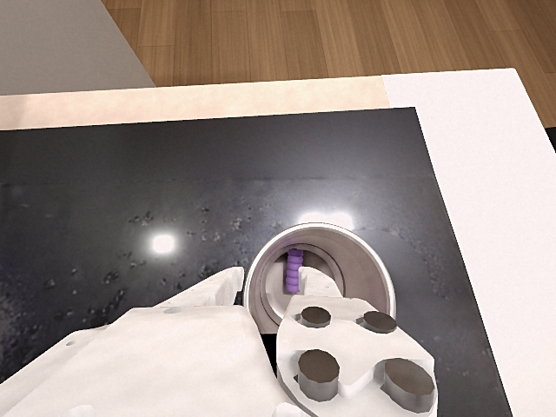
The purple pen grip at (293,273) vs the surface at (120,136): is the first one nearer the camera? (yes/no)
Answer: yes
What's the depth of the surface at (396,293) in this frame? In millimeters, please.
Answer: I'd say 218 millimeters.
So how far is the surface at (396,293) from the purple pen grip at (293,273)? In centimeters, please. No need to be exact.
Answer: Straight line: 11 centimeters.
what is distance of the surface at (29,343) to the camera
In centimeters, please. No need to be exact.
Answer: Depth: 20 centimeters.
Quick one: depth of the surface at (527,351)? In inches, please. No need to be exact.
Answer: I'd estimate 8 inches.
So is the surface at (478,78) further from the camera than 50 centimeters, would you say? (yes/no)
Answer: no
